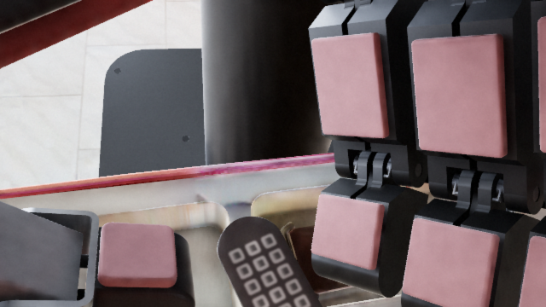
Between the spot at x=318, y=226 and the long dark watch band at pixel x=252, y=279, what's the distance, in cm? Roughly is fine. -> As the crow flies, the spot at x=318, y=226 to the long dark watch band at pixel x=252, y=279 is 3 cm.
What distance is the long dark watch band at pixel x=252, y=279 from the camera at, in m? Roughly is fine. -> From the viewpoint of this photo, the long dark watch band at pixel x=252, y=279 is 0.19 m away.
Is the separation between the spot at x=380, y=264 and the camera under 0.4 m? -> yes
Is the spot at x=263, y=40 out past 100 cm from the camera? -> no
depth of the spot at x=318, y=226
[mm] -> The range from the camera to the spot at x=318, y=226 is 171 mm.
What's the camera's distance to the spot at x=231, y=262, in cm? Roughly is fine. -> From the lens, the spot at x=231, y=262 is about 19 cm away.
